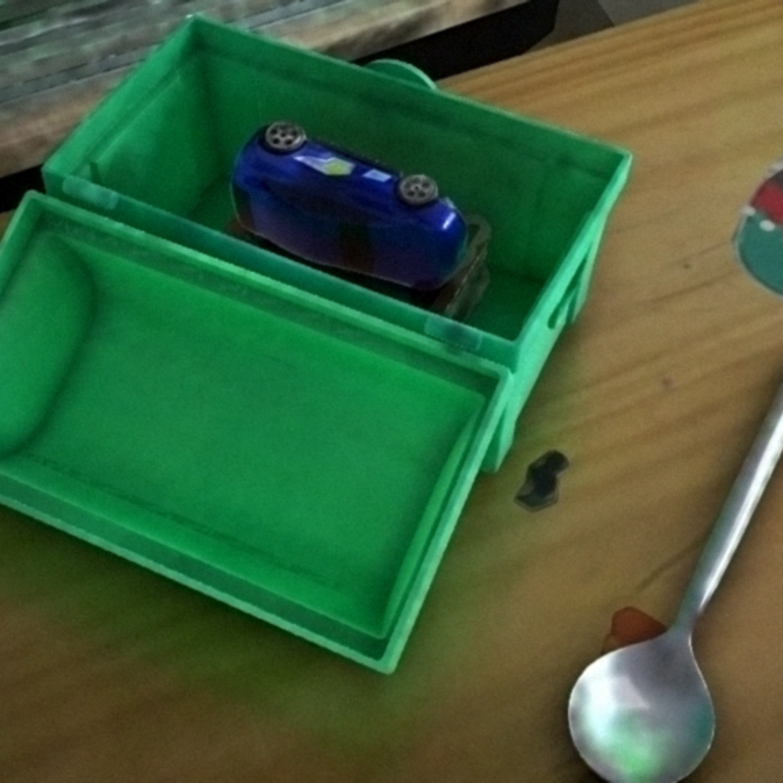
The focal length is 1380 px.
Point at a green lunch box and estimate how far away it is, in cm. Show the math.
Pixel: (287, 469)
Edge pixels: (22, 198), (516, 417)
Size in pixels = √((516 − 22)² + (417 − 198)²) = 540 px
Physical size ≈ 14.4 cm
Distance = focal length × physical size / size in pixels = 1380 × 14.4 / 540 = 36.8 cm
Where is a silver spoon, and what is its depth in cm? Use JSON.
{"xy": [664, 698], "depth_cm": 34.5}
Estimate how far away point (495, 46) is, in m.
1.01
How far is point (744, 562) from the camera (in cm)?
37.3
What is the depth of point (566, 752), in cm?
33.7
